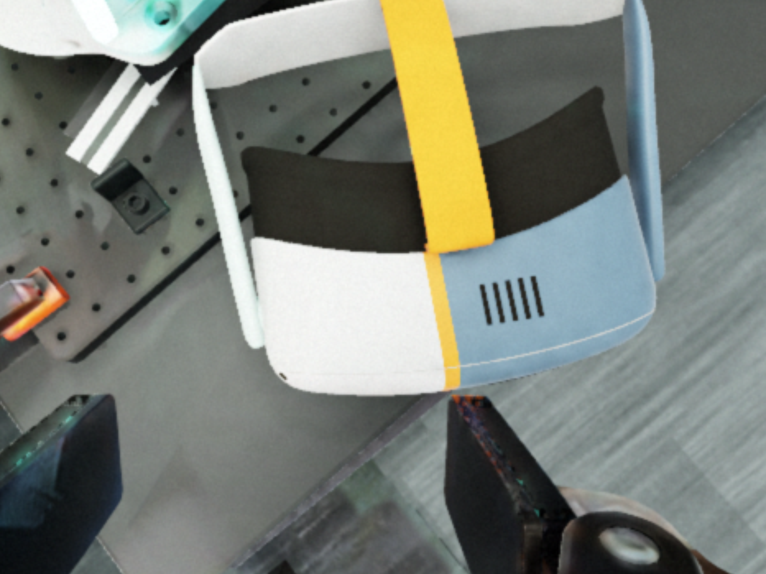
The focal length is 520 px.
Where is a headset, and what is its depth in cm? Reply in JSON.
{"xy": [416, 314], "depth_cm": 20.0}
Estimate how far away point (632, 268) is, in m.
0.206
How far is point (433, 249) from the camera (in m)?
0.196
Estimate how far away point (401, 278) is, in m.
0.202
